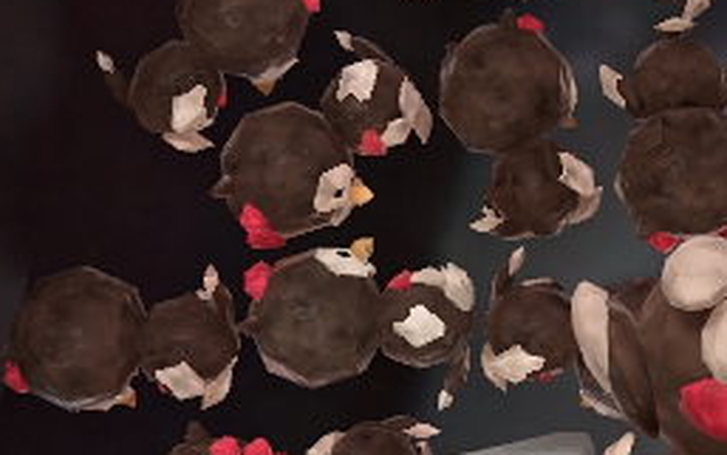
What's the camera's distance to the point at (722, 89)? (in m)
0.276 m.
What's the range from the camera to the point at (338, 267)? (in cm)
27.2 cm.
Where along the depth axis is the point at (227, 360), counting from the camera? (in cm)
28.1 cm.
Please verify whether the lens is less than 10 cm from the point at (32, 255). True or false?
False.
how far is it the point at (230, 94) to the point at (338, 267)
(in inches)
1.8 in.
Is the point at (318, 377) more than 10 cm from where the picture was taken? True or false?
True.
